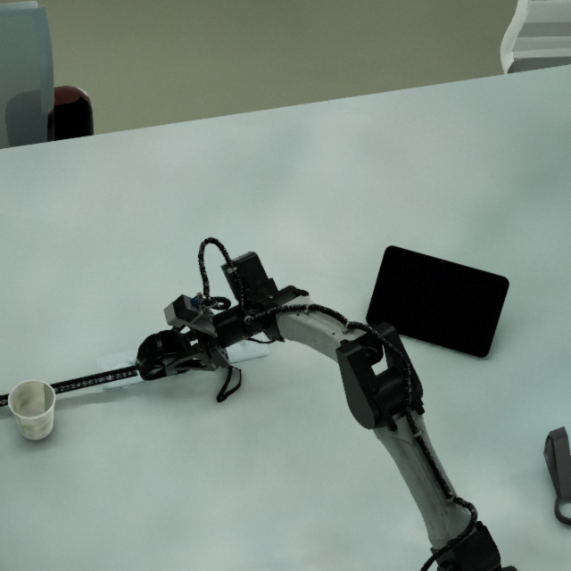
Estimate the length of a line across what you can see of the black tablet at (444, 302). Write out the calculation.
Actual size ≈ 22.4 cm
Edge pixels: (375, 283), (498, 318)
Apparent size = sqrt((498 - 375)^2 + (318 - 283)^2) = 128 px
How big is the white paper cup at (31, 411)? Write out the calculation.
Actual size ≈ 9.9 cm
Edge pixels: (31, 380), (31, 439)
Apparent size = 439 - 380 = 59 px
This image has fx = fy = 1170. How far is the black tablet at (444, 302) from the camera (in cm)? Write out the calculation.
Distance = focal length * actual size / apparent size = 1170 * 22.4 / 128 = 204.8 cm
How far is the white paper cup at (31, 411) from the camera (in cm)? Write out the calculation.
Distance = focal length * actual size / apparent size = 1170 * 9.9 / 59 = 196.3 cm
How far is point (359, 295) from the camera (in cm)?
214.6
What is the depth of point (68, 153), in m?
2.325
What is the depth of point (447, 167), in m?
2.382
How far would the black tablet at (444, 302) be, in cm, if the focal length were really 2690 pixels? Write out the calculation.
Distance = focal length * actual size / apparent size = 2690 * 22.4 / 128 = 470.7 cm
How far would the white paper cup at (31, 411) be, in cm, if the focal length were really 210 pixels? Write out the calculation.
Distance = focal length * actual size / apparent size = 210 * 9.9 / 59 = 35.2 cm
